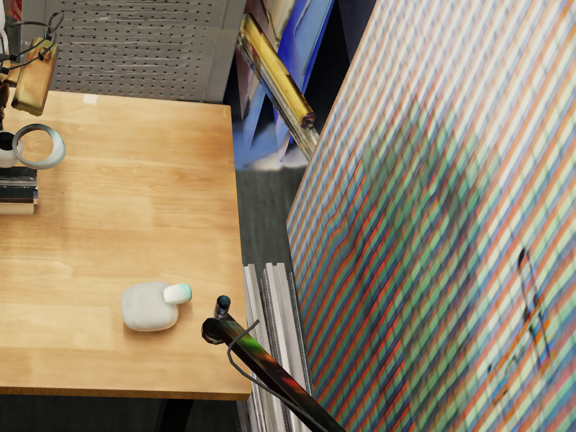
Not the pixel distance, the real one: how far is the spot at pixel x=149, y=381 from the light grey rounded gadget at x=163, y=299 (metres)? Return JSON. -> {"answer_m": 0.13}
Not the pixel distance, the real one: how far is the spot at pixel x=79, y=337 from the controller at x=12, y=150 (metres)? Return JSON. -> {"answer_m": 0.30}
Work out how far the controller at x=12, y=150 is from the camera's viewpoint. In metres, please. Return JSON. -> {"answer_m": 1.73}
Determine the distance from the spot at pixel x=195, y=347 to the spot at pixel x=232, y=371. In metres, please. Return JSON. -> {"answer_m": 0.07}
I want to know how far the light grey rounded gadget at x=163, y=299 is from the camera. In metres, please. Return JSON. -> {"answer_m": 1.72}
How far is the spot at pixel x=124, y=215 from me, looking through this camera (metres)? Return JSON. -> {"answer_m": 1.88}
how far is the spot at pixel x=214, y=210 from the spot at pixel x=124, y=215 in real life
In metres, please. Return JSON. -> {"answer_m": 0.16}
depth from camera for the spot at pixel x=195, y=347
In metres, please. Return JSON. -> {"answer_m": 1.76}
